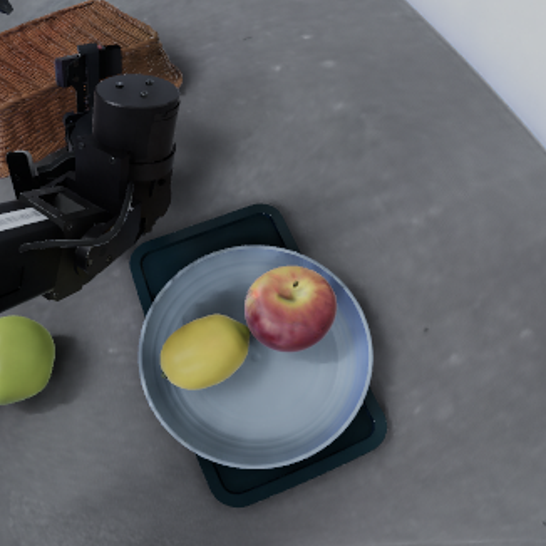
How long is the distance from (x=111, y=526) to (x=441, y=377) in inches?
12.84

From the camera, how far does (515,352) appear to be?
0.44 metres

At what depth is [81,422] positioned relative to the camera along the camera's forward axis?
41.5 centimetres

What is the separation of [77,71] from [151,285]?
0.689 ft

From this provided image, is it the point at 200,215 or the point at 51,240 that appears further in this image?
the point at 200,215

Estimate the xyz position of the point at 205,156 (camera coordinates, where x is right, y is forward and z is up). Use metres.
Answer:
(-0.078, 0.542, 0.130)

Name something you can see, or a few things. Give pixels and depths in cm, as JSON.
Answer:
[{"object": "yellow lemon", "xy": [216, 355], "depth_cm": 38.0}, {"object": "green fruit", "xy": [15, 342], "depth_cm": 37.5}]

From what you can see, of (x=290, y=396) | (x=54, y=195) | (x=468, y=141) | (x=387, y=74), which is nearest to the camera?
(x=54, y=195)

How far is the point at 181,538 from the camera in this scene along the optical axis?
0.38m

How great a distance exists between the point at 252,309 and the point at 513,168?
1.248 feet

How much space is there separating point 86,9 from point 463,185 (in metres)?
0.52

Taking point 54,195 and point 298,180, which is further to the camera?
point 298,180

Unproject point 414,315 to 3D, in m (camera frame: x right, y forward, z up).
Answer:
(0.136, 0.463, -0.043)

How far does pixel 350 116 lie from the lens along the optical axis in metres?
0.57

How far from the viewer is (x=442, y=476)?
15.60 inches

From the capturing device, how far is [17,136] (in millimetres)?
433

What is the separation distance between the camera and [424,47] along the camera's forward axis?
2.082 ft

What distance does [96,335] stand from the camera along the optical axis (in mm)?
451
